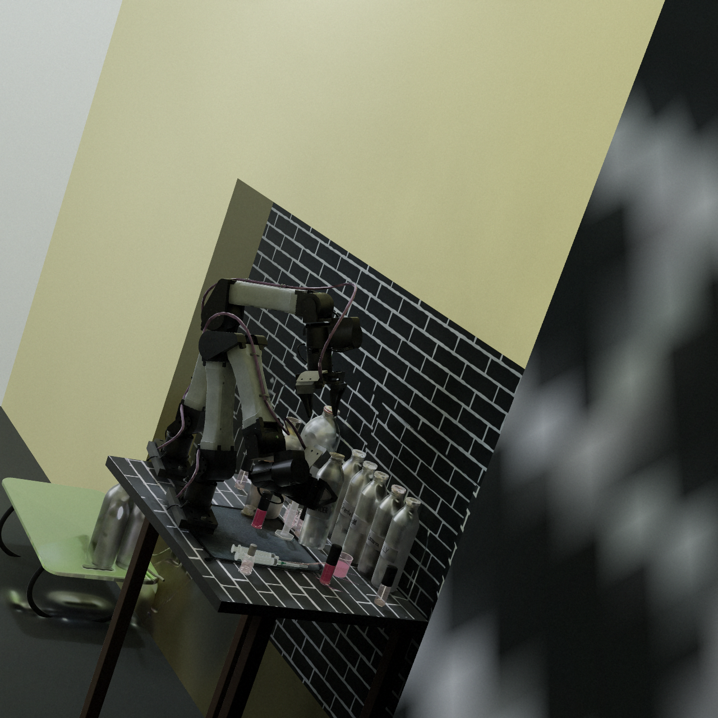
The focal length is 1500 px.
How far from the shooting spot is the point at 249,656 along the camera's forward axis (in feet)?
10.151

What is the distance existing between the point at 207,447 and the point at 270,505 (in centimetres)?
30.9

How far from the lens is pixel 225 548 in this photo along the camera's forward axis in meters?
3.264

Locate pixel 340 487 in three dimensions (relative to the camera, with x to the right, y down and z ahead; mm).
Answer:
(-41, 283, 3292)

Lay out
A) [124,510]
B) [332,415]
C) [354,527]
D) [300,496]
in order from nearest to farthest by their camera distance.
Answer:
[300,496] < [354,527] < [332,415] < [124,510]

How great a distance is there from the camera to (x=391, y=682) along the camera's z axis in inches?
129.79

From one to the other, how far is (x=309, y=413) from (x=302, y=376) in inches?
4.08

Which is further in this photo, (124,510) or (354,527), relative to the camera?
(124,510)

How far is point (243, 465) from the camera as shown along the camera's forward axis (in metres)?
3.662

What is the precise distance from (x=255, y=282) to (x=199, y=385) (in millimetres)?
282

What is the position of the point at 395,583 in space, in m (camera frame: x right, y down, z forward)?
(0.081, 0.501, 3.342)

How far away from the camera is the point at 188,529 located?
3.291 meters

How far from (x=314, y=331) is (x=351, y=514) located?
1.460 feet

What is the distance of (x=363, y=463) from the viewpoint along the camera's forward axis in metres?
3.490

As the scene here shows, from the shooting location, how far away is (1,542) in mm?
4577

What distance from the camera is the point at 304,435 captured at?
3668mm

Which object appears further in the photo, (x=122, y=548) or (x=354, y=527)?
(x=122, y=548)
